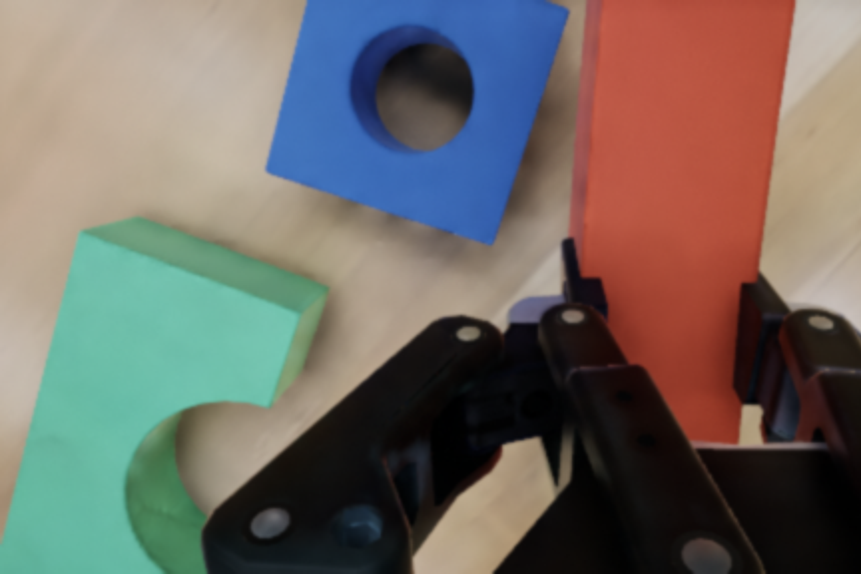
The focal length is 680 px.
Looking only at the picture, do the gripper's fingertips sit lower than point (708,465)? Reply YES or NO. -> NO.
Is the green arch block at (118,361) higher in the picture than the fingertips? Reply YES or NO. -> NO.
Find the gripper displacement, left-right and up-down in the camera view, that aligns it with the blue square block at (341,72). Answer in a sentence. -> Jog 0.085 m to the left and 0.037 m up.
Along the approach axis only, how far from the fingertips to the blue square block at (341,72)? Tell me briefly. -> 0.062 m from the fingertips.
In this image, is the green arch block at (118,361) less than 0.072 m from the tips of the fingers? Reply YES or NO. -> NO
